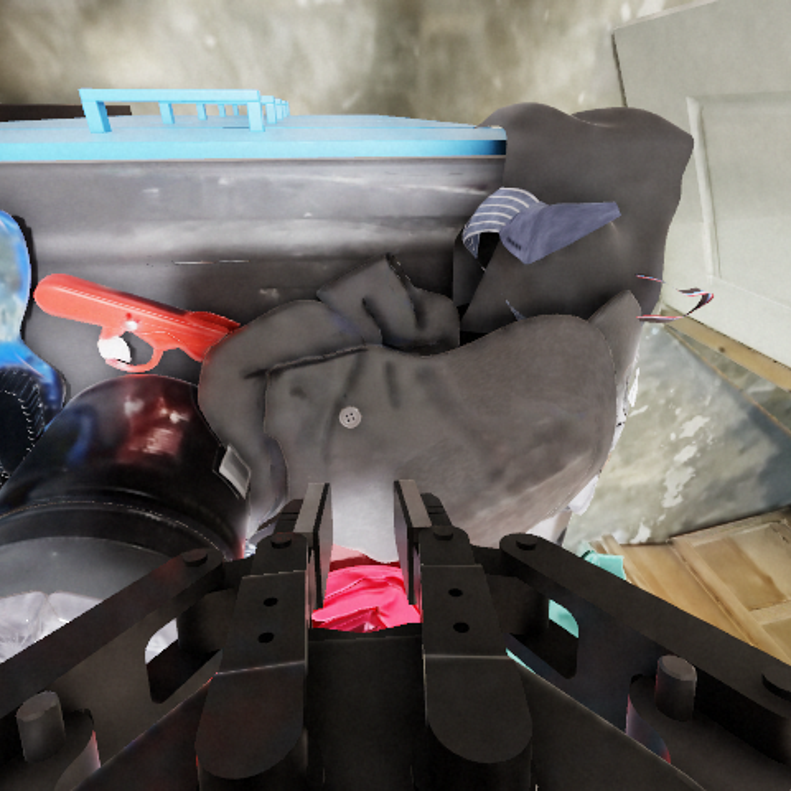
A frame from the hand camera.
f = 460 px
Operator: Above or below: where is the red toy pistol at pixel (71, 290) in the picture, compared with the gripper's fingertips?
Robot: above
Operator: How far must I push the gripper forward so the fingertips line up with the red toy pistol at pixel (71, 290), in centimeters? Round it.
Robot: 10cm
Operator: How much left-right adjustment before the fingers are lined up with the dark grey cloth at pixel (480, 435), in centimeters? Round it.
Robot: 6cm to the right
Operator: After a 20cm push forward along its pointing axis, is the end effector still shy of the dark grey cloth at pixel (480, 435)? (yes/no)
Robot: no
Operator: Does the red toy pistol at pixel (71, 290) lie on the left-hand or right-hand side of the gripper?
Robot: left
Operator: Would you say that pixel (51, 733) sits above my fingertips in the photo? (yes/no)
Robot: no
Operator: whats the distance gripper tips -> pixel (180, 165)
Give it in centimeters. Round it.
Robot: 19cm
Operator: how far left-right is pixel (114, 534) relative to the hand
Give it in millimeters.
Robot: 98mm to the left
